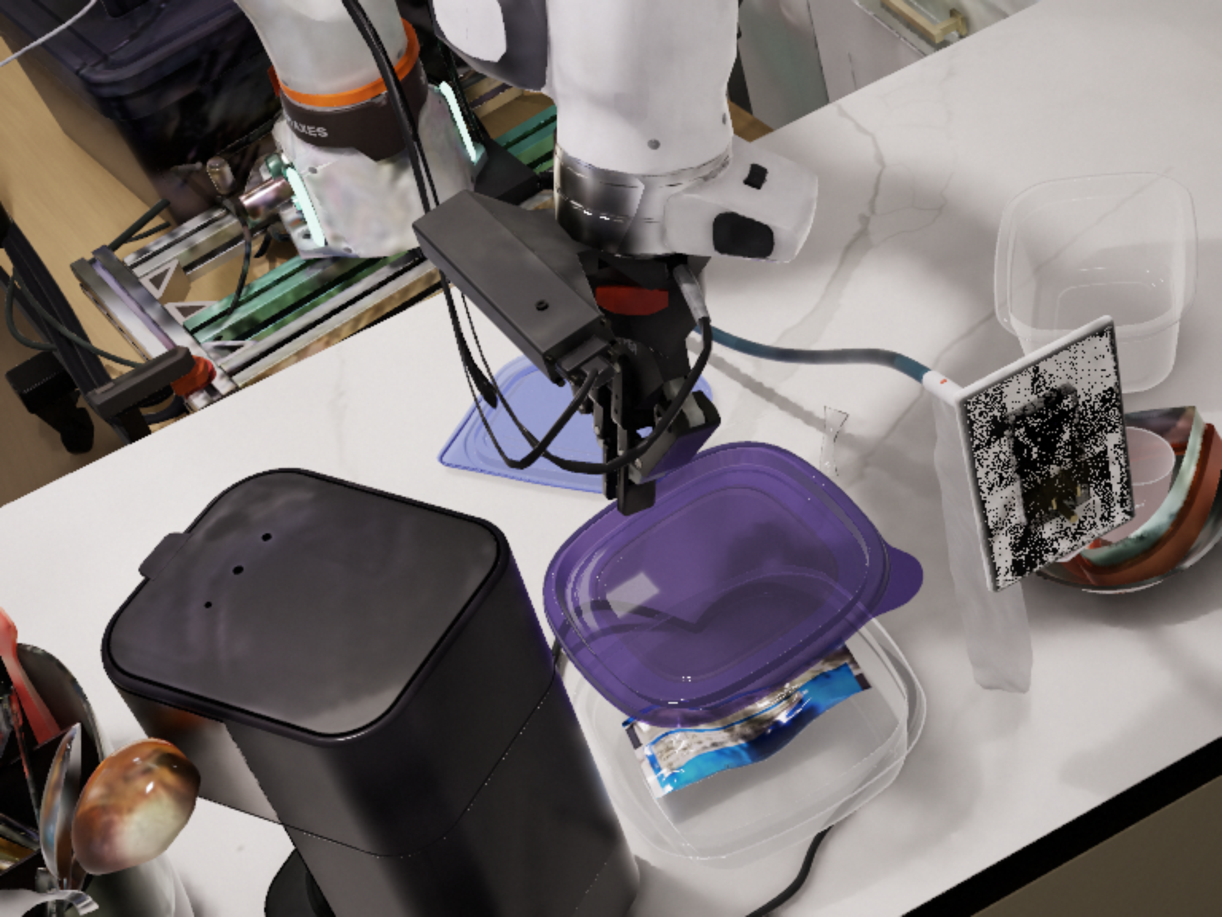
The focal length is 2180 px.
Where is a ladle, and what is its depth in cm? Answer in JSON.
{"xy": [115, 820], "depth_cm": 94.0}
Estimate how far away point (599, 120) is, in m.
1.039
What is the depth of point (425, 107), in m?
1.807
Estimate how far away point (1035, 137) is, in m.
1.513
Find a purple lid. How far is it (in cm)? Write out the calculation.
Location: (804, 558)
Opposite edges: (580, 674), (846, 493)
Size in the image = √((846 − 580)² + (674 − 493)²) = 322 px
Physical size ≈ 17.1 cm
Distance = focal length × physical size / size in the image = 2180 × 17.1 / 322 = 115.8 cm
